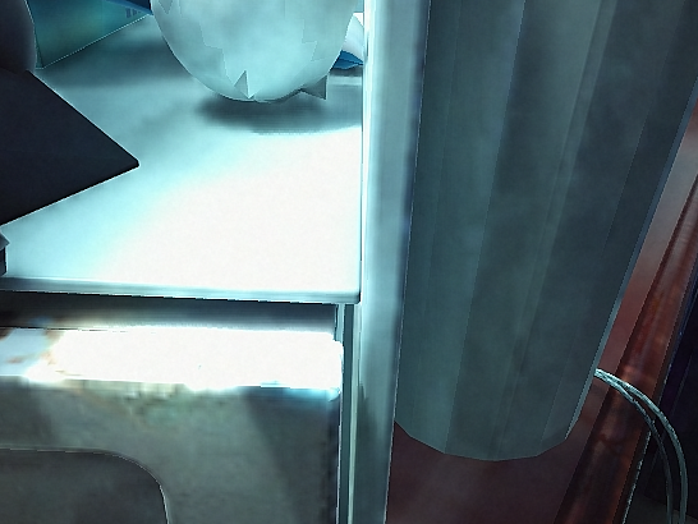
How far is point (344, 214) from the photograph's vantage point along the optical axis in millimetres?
87

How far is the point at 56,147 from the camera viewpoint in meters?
0.090

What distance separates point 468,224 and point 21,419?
5.7 cm

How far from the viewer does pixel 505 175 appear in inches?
3.13

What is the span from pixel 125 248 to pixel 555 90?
53mm

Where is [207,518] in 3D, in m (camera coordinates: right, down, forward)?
(-0.016, 0.029, 0.073)

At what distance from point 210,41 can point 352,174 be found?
34 millimetres

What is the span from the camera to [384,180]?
60mm

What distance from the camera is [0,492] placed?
0.075m

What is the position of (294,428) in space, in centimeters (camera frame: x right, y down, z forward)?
(-0.5, 1.7, 6.6)

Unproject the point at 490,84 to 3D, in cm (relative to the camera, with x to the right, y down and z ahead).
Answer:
(1.6, -2.0, 7.5)

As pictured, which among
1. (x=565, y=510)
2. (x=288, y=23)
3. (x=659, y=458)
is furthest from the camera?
(x=659, y=458)

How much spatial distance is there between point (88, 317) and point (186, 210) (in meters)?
0.020

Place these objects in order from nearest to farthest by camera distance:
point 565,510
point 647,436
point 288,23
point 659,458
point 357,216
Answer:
point 357,216 → point 288,23 → point 565,510 → point 647,436 → point 659,458

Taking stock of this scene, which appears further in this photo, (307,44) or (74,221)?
(307,44)

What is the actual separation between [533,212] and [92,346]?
54mm

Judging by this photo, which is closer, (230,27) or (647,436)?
(230,27)

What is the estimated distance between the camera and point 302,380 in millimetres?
64

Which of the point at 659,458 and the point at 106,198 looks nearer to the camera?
the point at 106,198

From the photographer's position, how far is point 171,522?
0.073 meters

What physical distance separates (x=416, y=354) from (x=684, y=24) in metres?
0.057

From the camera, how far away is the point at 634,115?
7.5 centimetres

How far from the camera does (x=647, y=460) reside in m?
1.265
